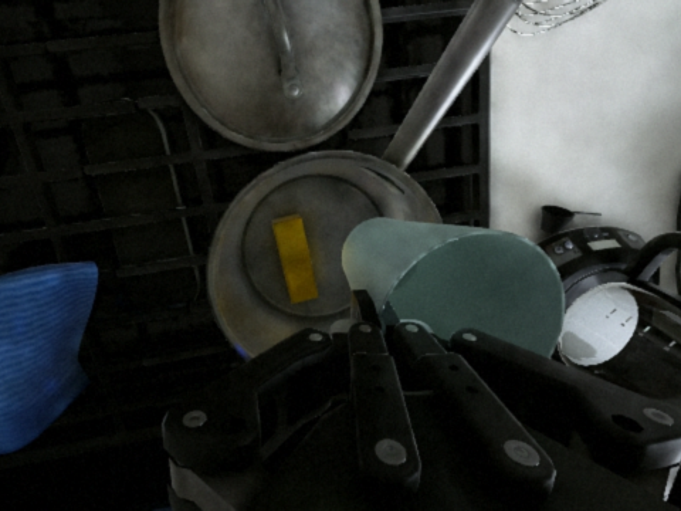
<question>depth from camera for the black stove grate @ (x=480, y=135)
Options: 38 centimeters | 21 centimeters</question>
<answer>38 centimeters</answer>
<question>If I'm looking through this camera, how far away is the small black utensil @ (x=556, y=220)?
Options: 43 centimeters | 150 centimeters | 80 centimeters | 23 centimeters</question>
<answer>43 centimeters</answer>
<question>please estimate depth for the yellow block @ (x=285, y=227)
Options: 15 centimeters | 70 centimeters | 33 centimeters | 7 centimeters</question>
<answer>33 centimeters</answer>
